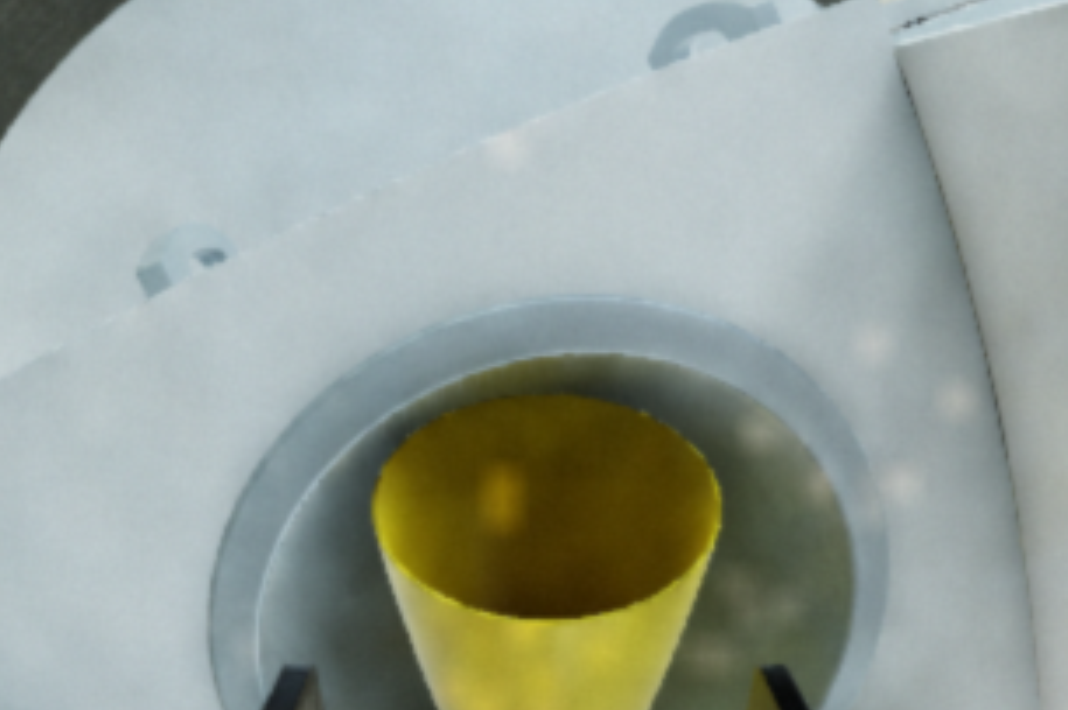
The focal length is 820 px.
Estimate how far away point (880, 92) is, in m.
0.171
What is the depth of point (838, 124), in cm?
17.0
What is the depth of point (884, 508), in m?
0.185
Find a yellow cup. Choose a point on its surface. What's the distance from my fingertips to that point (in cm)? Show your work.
Where the fingertips would meet: pixel (536, 669), depth ≈ 16.3 cm
Yellow cup: pixel (534, 592), depth ≈ 23.5 cm
Ahead = object depth − fingertip depth = 23.5 − 16.3 = 7.2 cm
Right of the fingertips ≈ 0.0 cm
Down from the fingertips ≈ 0.7 cm
Distance = √(ahead² + right² + down²) = √(7.2² + 0.0² + 0.7²) = 7.2 cm
